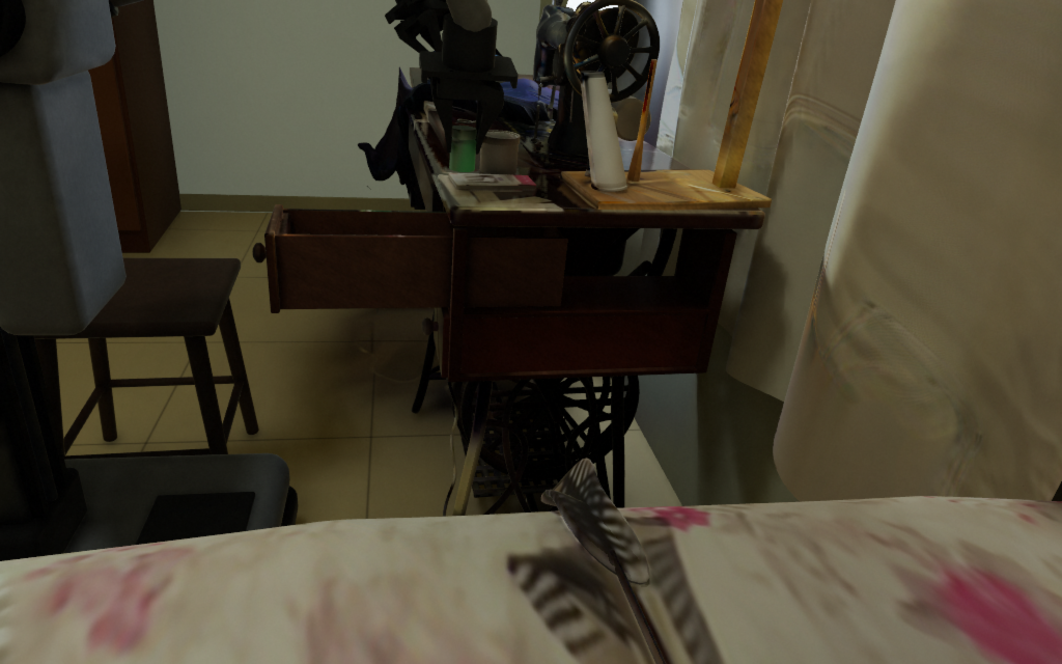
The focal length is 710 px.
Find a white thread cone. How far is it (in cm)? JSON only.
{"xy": [599, 163], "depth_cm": 87.0}
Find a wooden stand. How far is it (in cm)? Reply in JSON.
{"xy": [647, 187], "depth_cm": 91.8}
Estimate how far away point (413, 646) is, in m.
0.33
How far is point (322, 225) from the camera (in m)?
0.90
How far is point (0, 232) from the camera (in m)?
0.75
